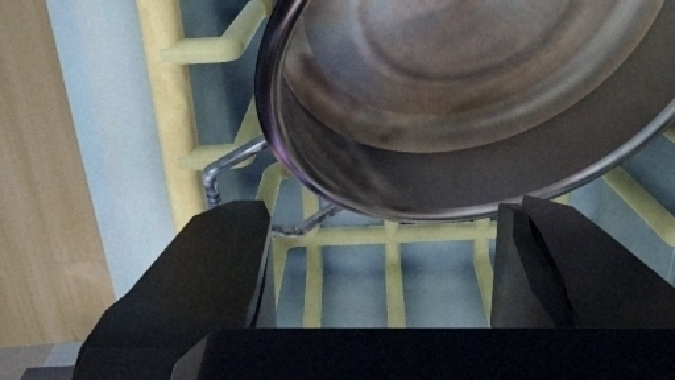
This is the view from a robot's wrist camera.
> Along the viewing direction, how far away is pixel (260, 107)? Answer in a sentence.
The depth of pixel (260, 107) is 14.1 centimeters.
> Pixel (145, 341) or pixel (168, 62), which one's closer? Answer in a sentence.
The nearer to the camera, of pixel (168, 62) and pixel (145, 341), is pixel (145, 341).
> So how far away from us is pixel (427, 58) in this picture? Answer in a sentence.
In this image, the depth of pixel (427, 58) is roughly 17.5 centimeters.
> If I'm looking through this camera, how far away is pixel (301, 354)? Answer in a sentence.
Pixel (301, 354) sits 3.3 centimeters from the camera.
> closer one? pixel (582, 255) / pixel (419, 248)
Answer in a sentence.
Looking at pixel (582, 255) and pixel (419, 248), what sits nearer the lens is pixel (582, 255).
